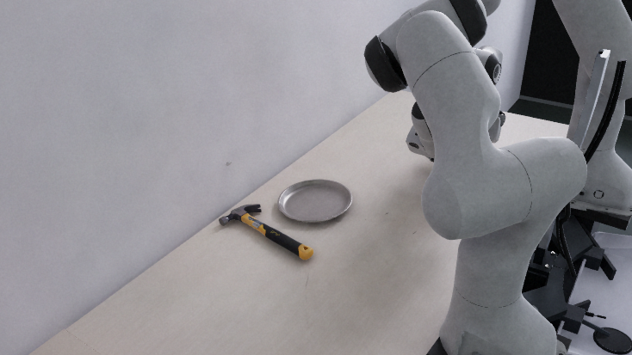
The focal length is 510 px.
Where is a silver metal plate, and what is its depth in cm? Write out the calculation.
Position in the image: (292, 204)
Edge pixels: (277, 200), (352, 200)
Apparent size = 352 − 277 = 75 px
True size ≈ 20.3 cm
Depth = focal length × true size ÷ apparent size = 510 × 20.3 ÷ 75 = 138.0 cm
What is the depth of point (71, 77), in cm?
92.2
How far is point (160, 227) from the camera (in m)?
1.210
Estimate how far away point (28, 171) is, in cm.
91.1
